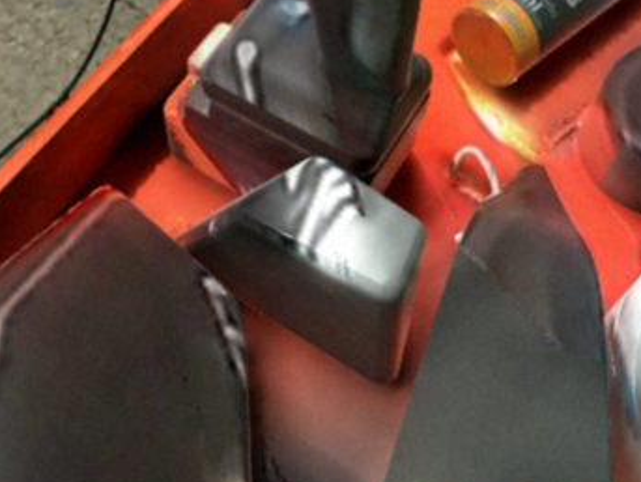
Prompt: What's the range from the camera to the dark grey panel @ 522,331?
Response: approx. 34.1cm

Prompt: Which sits closer to the camera, point 27,262 or the white cable tie @ 496,189, in this frame?
Response: point 27,262

Prompt: is the camera less than 23cm away from the glossy wedge-shaped block @ 350,279
True or false?
Response: false

Prompt: Which one is deeper in the image, point 64,277 or point 187,184?
Response: point 187,184

Prompt: In this picture, how far from the camera is point 215,66?
Response: approx. 39.3cm

Prompt: How far back from the lens is point 320,391?
Response: approx. 41.7cm

Prompt: What is the true 3D distance from the glossy wedge-shaped block @ 350,279 to point 346,77?
Response: approx. 8.0cm

Prompt: Point 172,45 vs point 346,77, which is nearer the lens?
Response: point 346,77

